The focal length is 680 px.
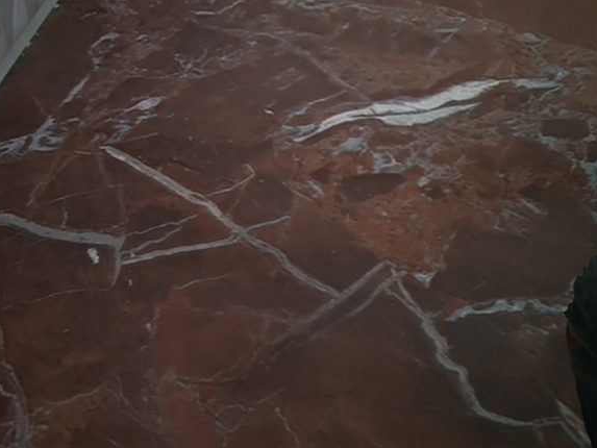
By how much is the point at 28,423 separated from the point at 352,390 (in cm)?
11.8

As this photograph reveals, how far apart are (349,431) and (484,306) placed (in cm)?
6.9

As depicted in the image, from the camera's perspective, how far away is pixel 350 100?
32.6 centimetres

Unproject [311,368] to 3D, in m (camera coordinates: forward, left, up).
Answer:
(0.248, -0.005, -0.052)

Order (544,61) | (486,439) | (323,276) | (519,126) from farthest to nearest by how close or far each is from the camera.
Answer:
(544,61) > (519,126) > (323,276) > (486,439)

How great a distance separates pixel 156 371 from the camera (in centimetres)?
25.5

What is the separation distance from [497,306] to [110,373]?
0.15 meters

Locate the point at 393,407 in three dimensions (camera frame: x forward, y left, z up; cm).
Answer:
(23.5, -3.3, -6.3)

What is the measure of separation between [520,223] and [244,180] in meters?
0.12

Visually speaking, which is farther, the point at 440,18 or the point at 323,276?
the point at 440,18

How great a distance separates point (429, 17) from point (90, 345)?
23.3 cm

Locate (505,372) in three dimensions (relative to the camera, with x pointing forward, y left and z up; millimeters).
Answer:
(237, -72, -52)

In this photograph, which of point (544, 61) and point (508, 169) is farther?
point (544, 61)

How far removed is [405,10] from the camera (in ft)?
1.18

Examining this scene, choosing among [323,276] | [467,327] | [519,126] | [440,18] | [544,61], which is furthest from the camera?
[440,18]

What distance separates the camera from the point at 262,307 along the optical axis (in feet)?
0.87

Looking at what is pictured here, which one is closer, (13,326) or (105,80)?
(13,326)

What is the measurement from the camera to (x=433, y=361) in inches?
9.58

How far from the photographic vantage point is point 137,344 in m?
0.26

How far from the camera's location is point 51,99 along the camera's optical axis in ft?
1.16

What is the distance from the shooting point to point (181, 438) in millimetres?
238

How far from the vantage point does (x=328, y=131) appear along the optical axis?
316 millimetres

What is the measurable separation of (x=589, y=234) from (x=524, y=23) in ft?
0.43
